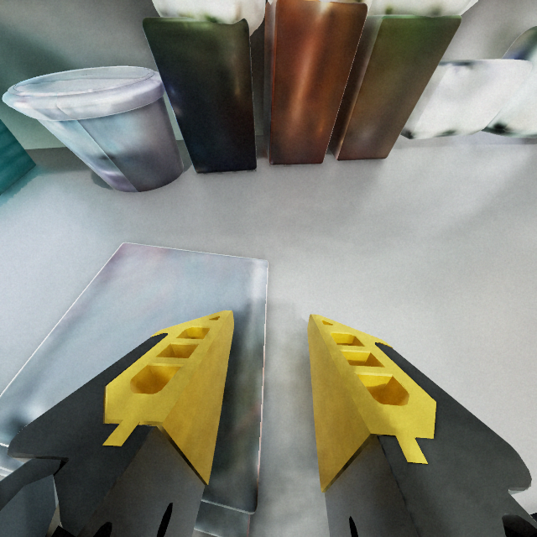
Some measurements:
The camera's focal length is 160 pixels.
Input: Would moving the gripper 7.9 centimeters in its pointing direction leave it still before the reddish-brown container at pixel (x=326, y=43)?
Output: yes
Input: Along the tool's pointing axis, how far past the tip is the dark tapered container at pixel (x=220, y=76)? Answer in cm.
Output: The dark tapered container at pixel (x=220, y=76) is 16.6 centimeters ahead.
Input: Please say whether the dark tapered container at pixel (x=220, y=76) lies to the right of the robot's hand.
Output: no
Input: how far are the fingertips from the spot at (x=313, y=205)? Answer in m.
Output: Around 0.159 meters to the spot at (x=313, y=205).
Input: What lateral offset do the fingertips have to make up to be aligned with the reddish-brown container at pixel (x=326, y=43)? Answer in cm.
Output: About 4.8 centimeters to the right, I think.
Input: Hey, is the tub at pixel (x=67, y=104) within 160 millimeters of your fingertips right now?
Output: no
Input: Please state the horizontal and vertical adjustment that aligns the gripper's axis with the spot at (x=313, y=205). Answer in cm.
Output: The in-plane displacement from the gripper axis to the spot at (x=313, y=205) amounts to 4.8 centimeters to the right and 4.0 centimeters up.
